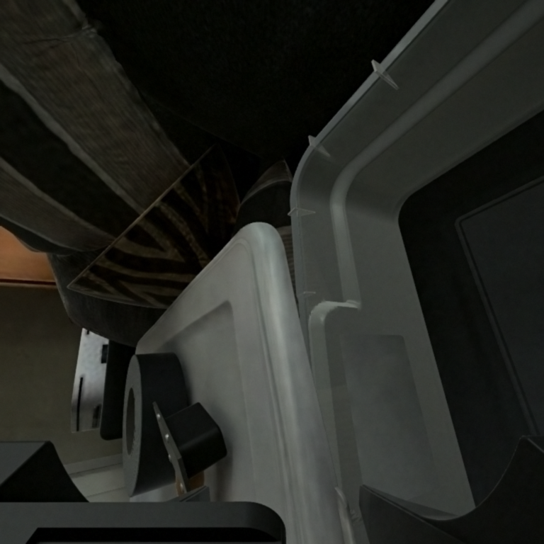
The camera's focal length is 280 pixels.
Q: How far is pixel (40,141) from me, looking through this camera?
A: 0.298 meters.
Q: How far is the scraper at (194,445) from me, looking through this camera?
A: 0.212 meters.
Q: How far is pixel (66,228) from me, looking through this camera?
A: 0.396 meters.
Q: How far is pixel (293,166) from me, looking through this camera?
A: 0.486 meters.
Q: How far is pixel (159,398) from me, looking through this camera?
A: 0.309 meters.
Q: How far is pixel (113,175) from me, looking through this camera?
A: 0.340 meters.
